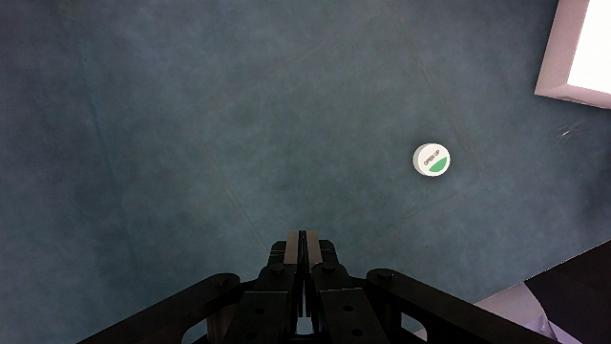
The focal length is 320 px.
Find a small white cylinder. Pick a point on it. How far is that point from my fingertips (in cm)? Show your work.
Where the fingertips would meet: at (302, 255), depth ≈ 14.9 cm
Small white cylinder: at (427, 157), depth ≈ 30.1 cm
Ahead = object depth - fingertip depth = 30.1 - 14.9 = 15.2 cm
Right of the fingertips ≈ 11.5 cm
Down from the fingertips ≈ -5.3 cm
Total distance = sqrt(ahead^2 + right^2 + down^2) = sqrt(15.2^2 + 11.5^2 + (-5.3)^2) = 19.8 cm
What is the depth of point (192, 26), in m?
0.303
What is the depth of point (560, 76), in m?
0.281
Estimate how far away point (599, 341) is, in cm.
49.1
